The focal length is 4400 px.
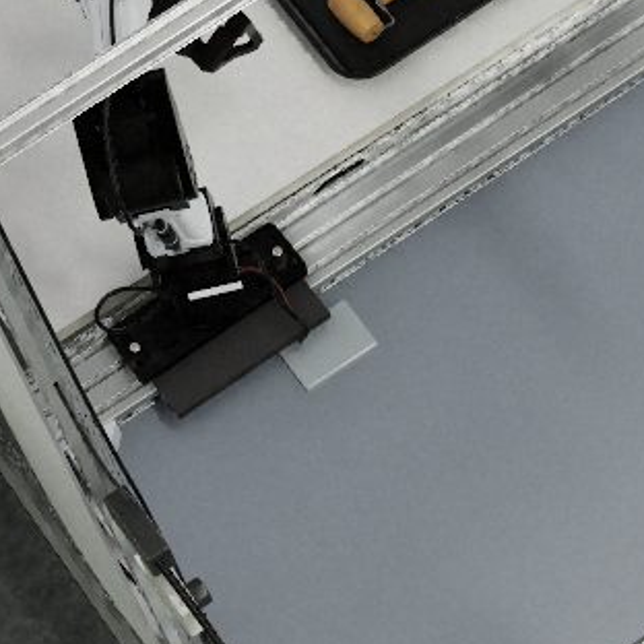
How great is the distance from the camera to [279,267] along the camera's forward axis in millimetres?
4304

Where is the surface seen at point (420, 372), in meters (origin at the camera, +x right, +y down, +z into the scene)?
(0.095, 0.049, 4.274)

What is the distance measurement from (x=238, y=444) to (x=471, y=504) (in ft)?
0.790

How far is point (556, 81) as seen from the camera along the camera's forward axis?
4.374 metres

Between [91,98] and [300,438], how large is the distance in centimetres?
97.5

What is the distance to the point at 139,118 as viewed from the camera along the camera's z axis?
3909 millimetres

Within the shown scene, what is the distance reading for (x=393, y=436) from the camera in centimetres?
424.7

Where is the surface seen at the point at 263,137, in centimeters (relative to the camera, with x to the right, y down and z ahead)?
(-5.9, -18.5, 440.2)

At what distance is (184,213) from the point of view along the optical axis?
13.269ft

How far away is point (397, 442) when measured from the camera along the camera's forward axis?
4.244 meters

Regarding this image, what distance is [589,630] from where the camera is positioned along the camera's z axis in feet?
13.522

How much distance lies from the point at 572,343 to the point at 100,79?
103.2 centimetres

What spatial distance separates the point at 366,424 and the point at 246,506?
0.463 ft

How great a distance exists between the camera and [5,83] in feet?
14.702

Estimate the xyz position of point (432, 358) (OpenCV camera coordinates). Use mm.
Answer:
(107, 35, 4279)

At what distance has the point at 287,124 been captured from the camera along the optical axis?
173.36 inches
